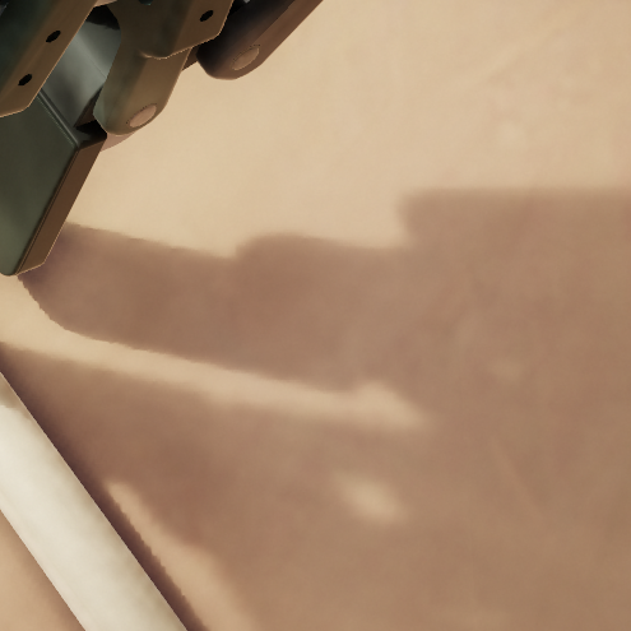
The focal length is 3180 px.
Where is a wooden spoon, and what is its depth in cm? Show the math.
Location: (93, 562)
Edges: (24, 541), (88, 495)
Size in pixels = √((88 - 24)² + (541 - 495)²) = 79 px
Actual size ≈ 1.2 cm
Distance from the camera = focal length × actual size / size in pixels = 3180 × 1.2 / 79 = 48.3 cm
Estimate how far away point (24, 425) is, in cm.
50.1
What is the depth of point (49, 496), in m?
0.49
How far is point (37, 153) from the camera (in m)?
0.50
